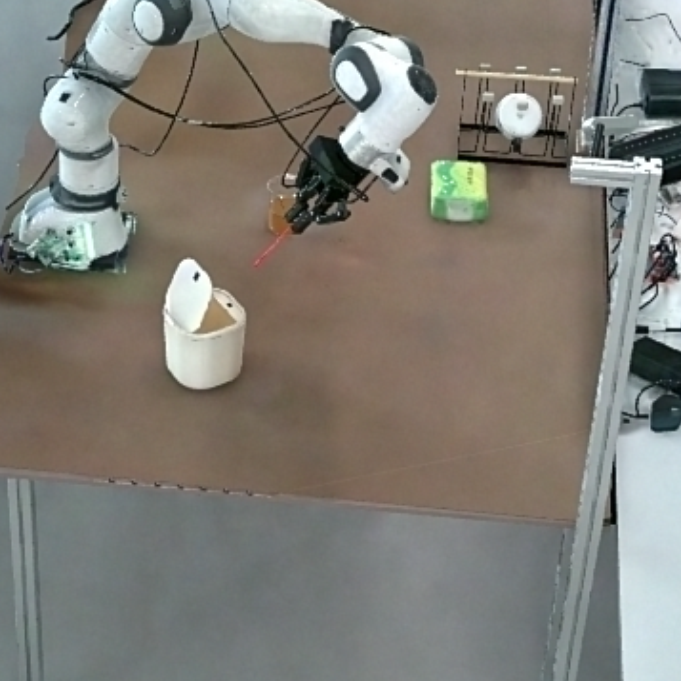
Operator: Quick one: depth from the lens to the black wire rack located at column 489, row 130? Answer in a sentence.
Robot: The distance from the camera to the black wire rack located at column 489, row 130 comes out to 4.7 m.
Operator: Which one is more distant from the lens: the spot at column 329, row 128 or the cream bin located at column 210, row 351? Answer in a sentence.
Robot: Of the spot at column 329, row 128 and the cream bin located at column 210, row 351, the one with the larger depth is the spot at column 329, row 128.
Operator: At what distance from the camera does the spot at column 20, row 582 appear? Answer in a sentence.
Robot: The camera is separated from the spot at column 20, row 582 by 4.1 m.
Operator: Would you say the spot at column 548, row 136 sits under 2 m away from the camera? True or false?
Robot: false
